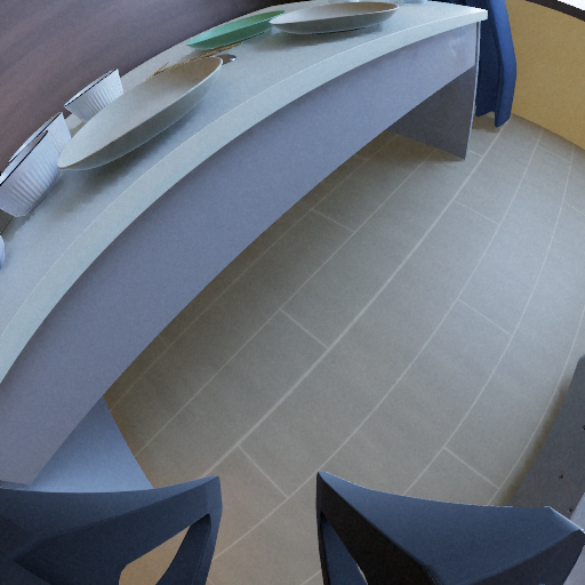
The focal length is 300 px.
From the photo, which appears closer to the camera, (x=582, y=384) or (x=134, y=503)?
(x=134, y=503)

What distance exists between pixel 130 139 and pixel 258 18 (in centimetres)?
51.0

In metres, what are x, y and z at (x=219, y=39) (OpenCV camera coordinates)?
(-0.117, -0.407, 0.349)

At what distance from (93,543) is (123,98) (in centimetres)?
41.5

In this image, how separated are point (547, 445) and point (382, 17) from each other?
2.272ft

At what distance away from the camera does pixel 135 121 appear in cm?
25.3

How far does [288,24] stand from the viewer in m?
0.28

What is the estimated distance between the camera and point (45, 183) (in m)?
0.23

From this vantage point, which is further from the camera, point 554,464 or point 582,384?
point 582,384

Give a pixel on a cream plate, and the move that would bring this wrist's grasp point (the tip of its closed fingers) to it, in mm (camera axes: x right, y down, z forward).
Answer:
(151, 105), offset (-155, -279, 189)

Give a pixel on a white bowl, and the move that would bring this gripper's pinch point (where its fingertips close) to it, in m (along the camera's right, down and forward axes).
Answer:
(30, 175), offset (-0.270, -0.188, 0.131)

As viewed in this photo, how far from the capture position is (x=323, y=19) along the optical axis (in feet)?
0.83

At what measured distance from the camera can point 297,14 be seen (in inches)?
13.64

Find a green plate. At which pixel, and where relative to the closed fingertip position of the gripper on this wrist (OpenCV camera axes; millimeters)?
(210, 41), offset (-125, -472, 271)

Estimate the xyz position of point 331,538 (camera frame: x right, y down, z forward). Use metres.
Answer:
(0.010, 0.065, 0.060)

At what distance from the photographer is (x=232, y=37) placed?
13.74 inches

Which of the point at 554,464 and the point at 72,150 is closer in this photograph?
the point at 72,150

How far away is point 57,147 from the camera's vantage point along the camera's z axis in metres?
0.30

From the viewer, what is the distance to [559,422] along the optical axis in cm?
33.5

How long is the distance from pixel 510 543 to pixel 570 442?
509mm
